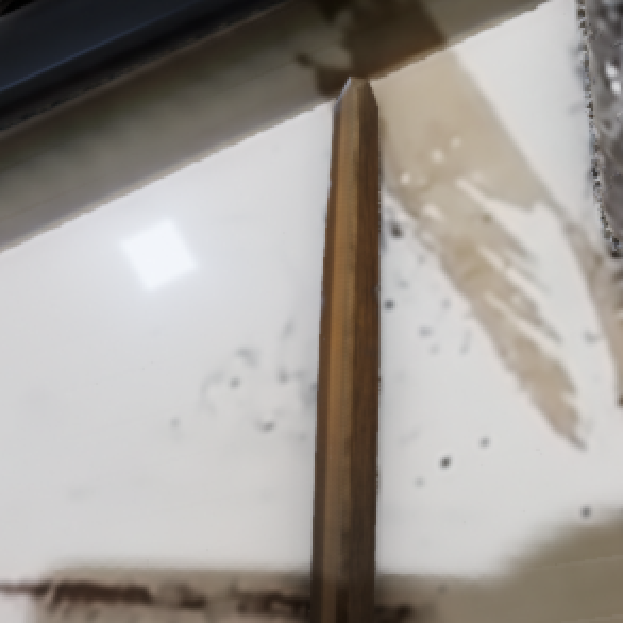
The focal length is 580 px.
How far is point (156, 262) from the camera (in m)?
0.135
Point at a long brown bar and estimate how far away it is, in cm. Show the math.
Location: (354, 400)
Endpoints: (314, 487), (375, 489)
Size in the image = sqrt((375 - 314)^2 + (489 - 487)^2) = 61 px
True size: about 1.3 cm
Distance from the camera = focal length * true size / size in the image = 580 * 1.3 / 61 = 12.4 cm
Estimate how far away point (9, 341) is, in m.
0.134
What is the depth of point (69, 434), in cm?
13.1
